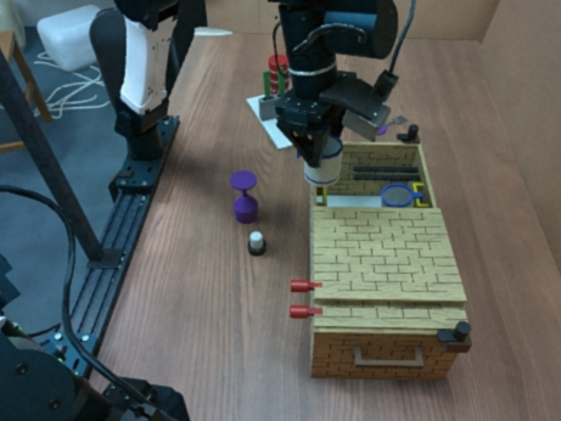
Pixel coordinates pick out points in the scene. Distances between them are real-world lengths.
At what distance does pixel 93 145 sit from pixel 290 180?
1.543 m

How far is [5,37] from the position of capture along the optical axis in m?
1.965

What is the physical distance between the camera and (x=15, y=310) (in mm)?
1610

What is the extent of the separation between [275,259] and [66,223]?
469 mm

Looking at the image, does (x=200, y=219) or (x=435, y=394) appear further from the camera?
(x=200, y=219)

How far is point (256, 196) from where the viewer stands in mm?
919

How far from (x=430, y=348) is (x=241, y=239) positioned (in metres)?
0.384

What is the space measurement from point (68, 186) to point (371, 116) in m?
0.438

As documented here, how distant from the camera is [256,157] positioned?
99.7 cm

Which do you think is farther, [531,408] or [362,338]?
[531,408]

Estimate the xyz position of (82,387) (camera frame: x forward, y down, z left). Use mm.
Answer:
(344, 127, 142)

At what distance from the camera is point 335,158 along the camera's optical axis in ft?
2.040

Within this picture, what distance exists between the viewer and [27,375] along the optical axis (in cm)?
25.5

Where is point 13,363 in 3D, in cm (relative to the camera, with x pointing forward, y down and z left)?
(25.2, 8.0, 13.9)

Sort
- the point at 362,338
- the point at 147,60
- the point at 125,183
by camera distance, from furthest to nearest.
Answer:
the point at 125,183 > the point at 147,60 > the point at 362,338

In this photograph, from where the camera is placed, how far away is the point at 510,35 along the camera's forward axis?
3.565 feet

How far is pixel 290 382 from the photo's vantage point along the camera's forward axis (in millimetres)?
668
